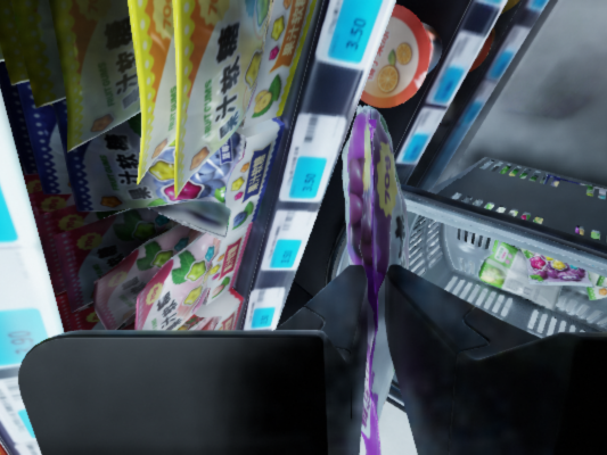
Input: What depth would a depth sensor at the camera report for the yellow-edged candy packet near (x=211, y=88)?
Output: 169 mm.
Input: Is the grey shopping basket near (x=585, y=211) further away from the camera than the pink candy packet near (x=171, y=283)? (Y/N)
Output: Y.
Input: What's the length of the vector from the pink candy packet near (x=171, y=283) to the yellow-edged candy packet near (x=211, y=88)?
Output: 175 mm.
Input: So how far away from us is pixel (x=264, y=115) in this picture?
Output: 261 mm.
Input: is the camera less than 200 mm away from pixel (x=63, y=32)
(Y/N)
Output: Y.
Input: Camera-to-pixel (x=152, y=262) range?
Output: 334 mm.
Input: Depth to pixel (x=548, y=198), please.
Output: 573 mm.
